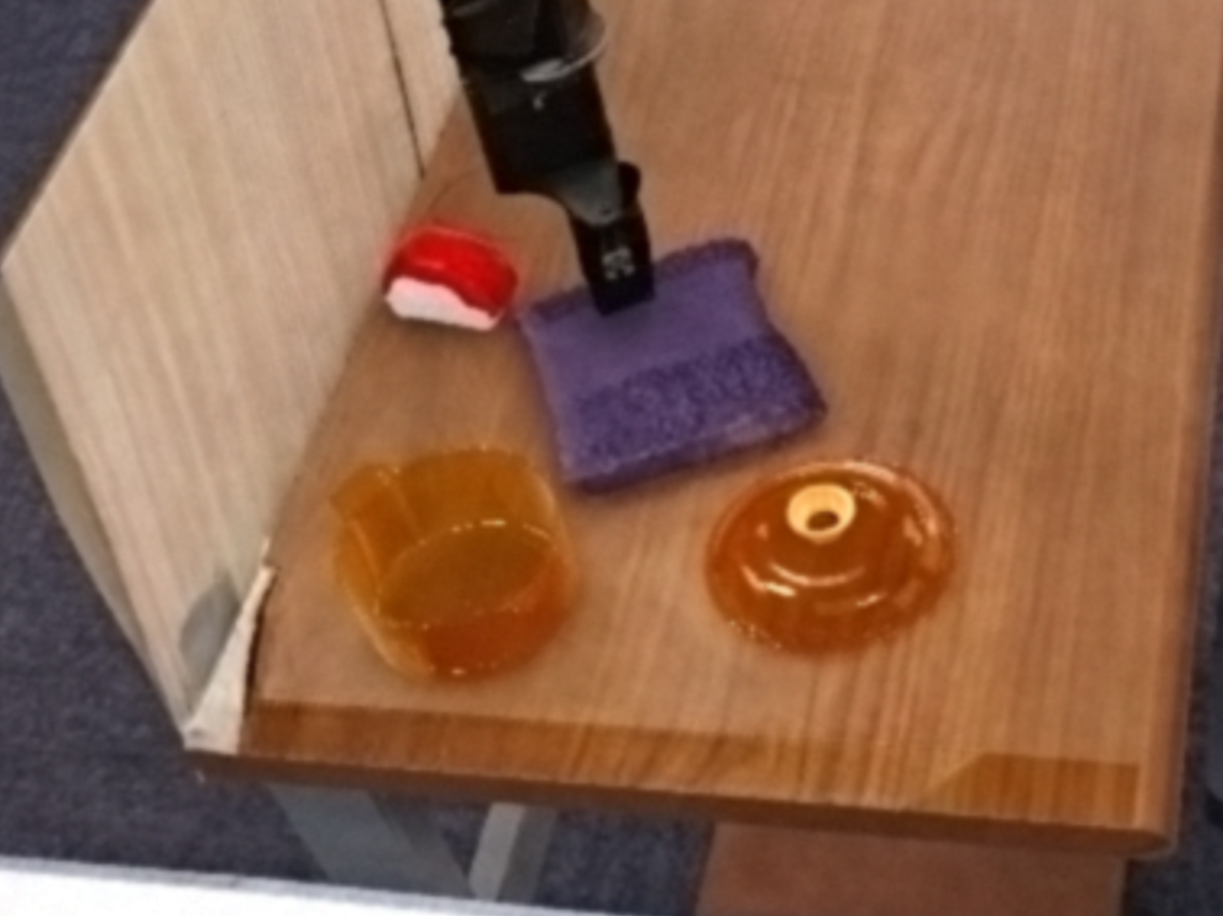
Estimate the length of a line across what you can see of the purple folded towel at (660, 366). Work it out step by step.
True size ≈ 9.2 cm
Edges: (547, 405), (776, 328)
Apparent size = √((776 - 547)² + (405 - 328)²) = 242 px
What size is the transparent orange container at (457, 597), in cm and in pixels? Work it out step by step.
True size ≈ 8.5 cm
Edges: (339, 588), (569, 544)
Apparent size = √((569 - 339)² + (588 - 544)²) = 234 px
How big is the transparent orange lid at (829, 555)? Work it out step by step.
True size ≈ 8.8 cm
Edges: (706, 555), (957, 555)
Apparent size = 957 - 706 = 251 px
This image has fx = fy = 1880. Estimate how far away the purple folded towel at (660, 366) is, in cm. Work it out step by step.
Distance from the camera = focal length × true size / apparent size = 1880 × 9.2 / 242 = 71.5 cm
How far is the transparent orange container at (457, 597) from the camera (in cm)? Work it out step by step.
Distance from the camera = focal length × true size / apparent size = 1880 × 8.5 / 234 = 68.3 cm
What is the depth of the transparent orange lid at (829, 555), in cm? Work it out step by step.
Distance from the camera = focal length × true size / apparent size = 1880 × 8.8 / 251 = 65.9 cm
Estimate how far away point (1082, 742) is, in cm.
59.7
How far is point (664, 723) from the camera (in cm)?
64.5
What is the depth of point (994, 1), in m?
0.82
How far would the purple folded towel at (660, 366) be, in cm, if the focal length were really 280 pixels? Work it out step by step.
Distance from the camera = focal length × true size / apparent size = 280 × 9.2 / 242 = 10.6 cm
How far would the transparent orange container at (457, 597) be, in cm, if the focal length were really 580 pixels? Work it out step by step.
Distance from the camera = focal length × true size / apparent size = 580 × 8.5 / 234 = 21.1 cm
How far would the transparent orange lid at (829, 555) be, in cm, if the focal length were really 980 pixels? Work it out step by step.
Distance from the camera = focal length × true size / apparent size = 980 × 8.8 / 251 = 34.4 cm
